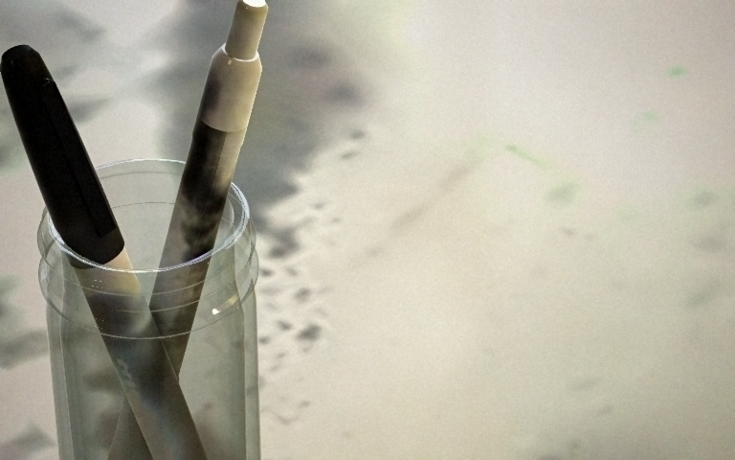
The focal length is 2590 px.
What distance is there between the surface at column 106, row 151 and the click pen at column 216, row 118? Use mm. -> Roughly 212 millimetres
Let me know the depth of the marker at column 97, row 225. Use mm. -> Roughly 524 millimetres
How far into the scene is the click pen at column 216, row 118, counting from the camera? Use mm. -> Roughly 523 millimetres
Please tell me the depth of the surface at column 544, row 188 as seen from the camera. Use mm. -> Roughly 711 millimetres
